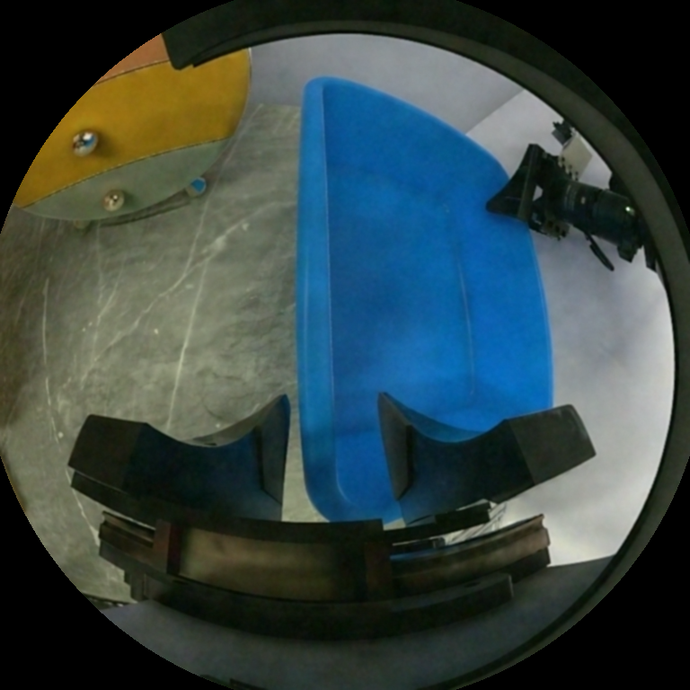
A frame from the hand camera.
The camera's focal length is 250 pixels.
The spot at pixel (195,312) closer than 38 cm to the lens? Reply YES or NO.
YES.
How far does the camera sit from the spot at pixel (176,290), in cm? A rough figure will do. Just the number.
20
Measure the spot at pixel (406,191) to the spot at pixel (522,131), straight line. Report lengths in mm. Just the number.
265
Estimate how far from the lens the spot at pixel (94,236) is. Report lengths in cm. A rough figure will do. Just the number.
16
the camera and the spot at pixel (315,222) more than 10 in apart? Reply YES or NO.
NO.
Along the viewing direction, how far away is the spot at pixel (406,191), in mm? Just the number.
325
